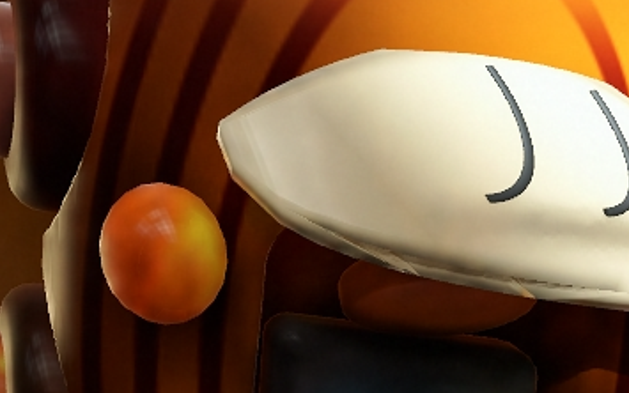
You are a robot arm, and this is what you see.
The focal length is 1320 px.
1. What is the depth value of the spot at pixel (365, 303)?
0.146m.
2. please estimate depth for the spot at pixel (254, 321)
0.146m.
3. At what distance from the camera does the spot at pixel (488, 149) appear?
0.137m.
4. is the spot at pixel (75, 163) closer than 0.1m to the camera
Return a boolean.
False
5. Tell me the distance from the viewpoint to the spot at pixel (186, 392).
0.149m.
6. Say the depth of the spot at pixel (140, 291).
0.133m.
